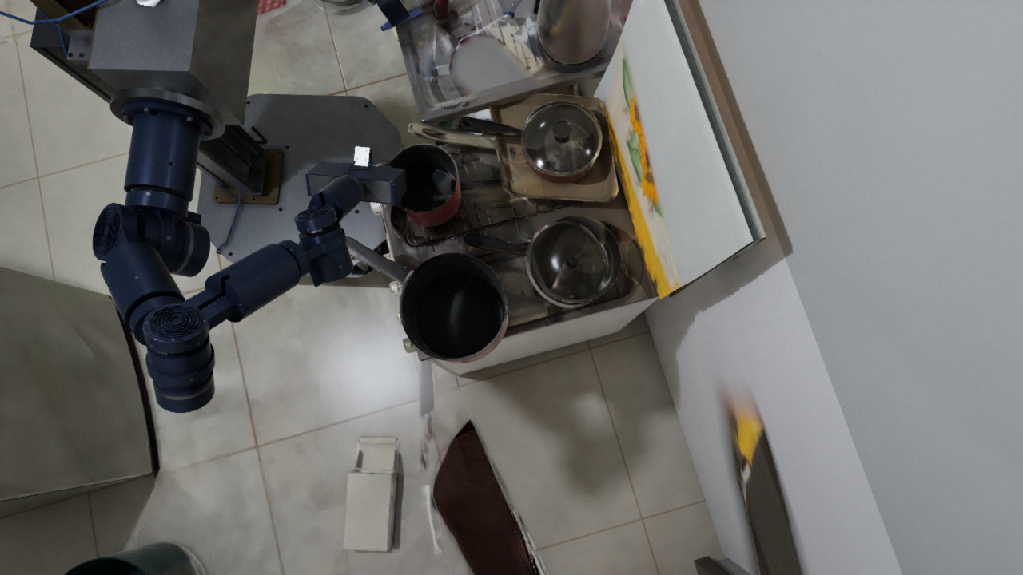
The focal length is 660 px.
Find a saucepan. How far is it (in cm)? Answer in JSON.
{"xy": [502, 132], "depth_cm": 141.6}
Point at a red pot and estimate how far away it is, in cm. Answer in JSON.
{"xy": [441, 323], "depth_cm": 142.7}
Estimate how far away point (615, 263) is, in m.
1.414
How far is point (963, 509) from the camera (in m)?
0.805
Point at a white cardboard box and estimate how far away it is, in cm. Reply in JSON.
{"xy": [371, 533], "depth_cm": 208.4}
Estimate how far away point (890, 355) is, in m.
0.868
